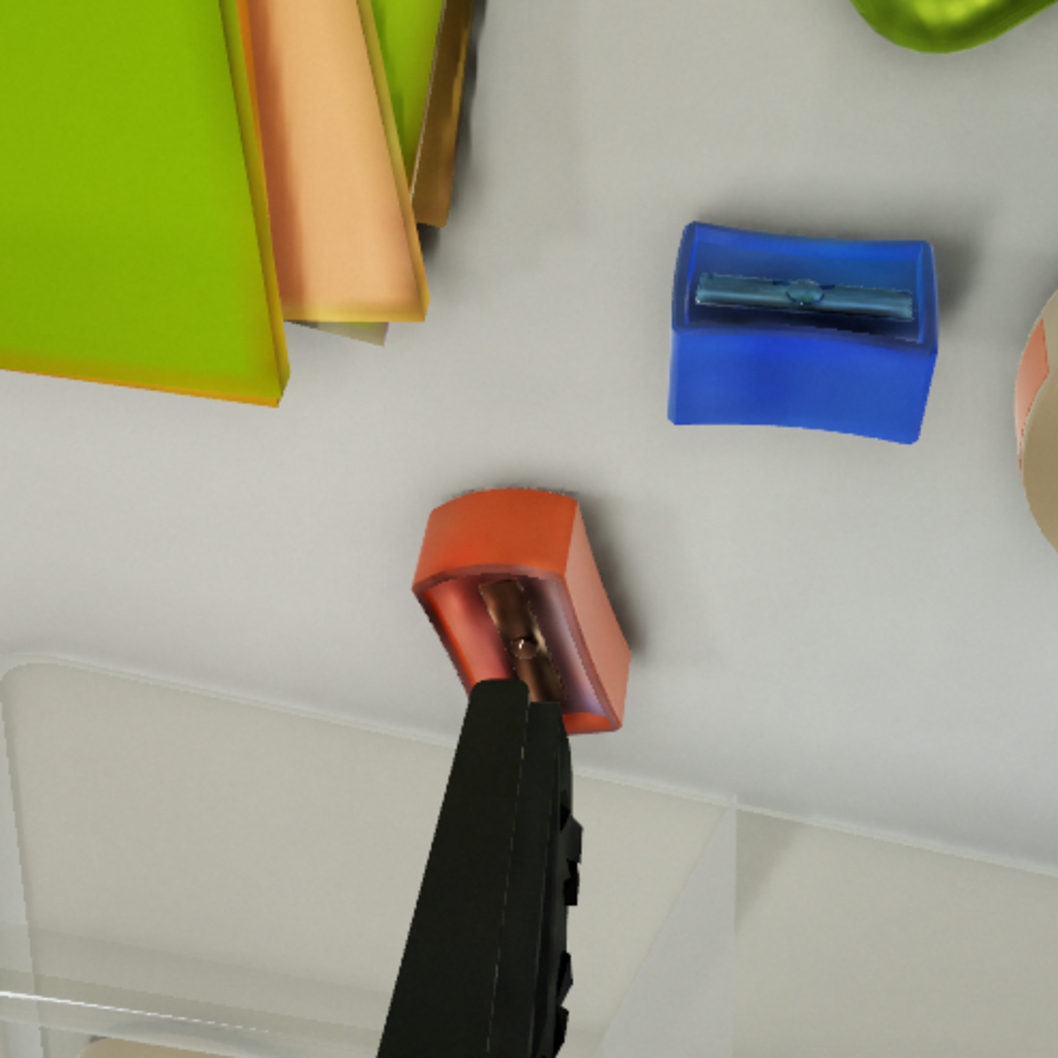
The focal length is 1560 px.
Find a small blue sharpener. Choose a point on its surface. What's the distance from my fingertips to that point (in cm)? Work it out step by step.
Where the fingertips would meet: pixel (856, 774), depth ≈ 10.6 cm
Small blue sharpener: pixel (805, 340), depth ≈ 14.8 cm
Ahead = object depth - fingertip depth = 14.8 - 10.6 = 4.2 cm
Right of the fingertips ≈ 0.0 cm
Down from the fingertips ≈ -3.7 cm
Total distance = sqrt(ahead^2 + right^2 + down^2) = sqrt(4.2^2 + 0.0^2 + (-3.7)^2) = 5.6 cm
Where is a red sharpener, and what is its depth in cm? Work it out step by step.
Pixel: (531, 608)
Edge pixels: (444, 647), (604, 590)
Size in pixels = sqrt((604 - 444)^2 + (647 - 590)^2) = 170 px
Actual size ≈ 2.2 cm
Distance from the camera = focal length * actual size / size in pixels = 1560 * 2.2 / 170 = 20.2 cm
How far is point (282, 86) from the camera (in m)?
0.13
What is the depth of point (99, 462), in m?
0.19
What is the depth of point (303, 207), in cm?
14.1
